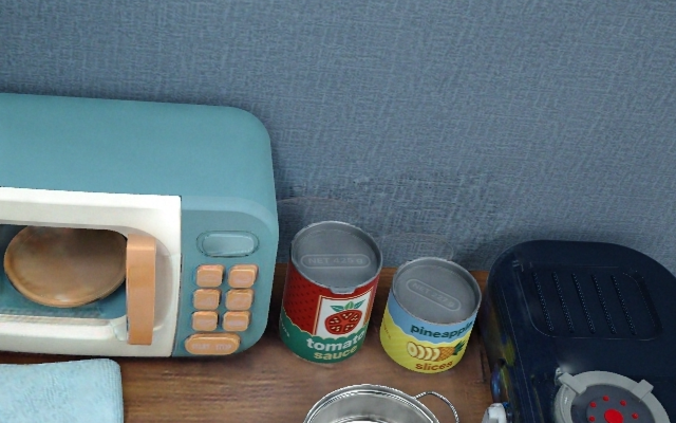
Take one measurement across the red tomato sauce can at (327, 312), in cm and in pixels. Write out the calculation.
Actual size ~ 6.4 cm
Opposite edges: (282, 305), (368, 320)
Apparent size = sqrt((368 - 282)**2 + (320 - 305)**2) = 87 px
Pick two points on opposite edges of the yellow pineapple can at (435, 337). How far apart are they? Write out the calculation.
Actual size ~ 6.4 cm
Opposite edges: (382, 321), (465, 347)
Apparent size = sqrt((465 - 382)**2 + (347 - 321)**2) = 87 px
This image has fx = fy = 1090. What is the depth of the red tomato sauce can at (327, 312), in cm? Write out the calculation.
Depth = focal length * actual size / apparent size = 1090 * 6.4 / 87 = 80.2 cm
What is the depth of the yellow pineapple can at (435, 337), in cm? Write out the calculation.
Depth = focal length * actual size / apparent size = 1090 * 6.4 / 87 = 80.2 cm
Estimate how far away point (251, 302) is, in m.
0.752
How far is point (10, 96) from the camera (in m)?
0.738
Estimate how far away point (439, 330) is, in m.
0.775
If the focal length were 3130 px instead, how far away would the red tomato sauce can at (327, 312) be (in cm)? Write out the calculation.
Depth = focal length * actual size / apparent size = 3130 * 6.4 / 87 = 230.3 cm
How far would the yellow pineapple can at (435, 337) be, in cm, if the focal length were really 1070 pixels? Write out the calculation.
Depth = focal length * actual size / apparent size = 1070 * 6.4 / 87 = 78.7 cm
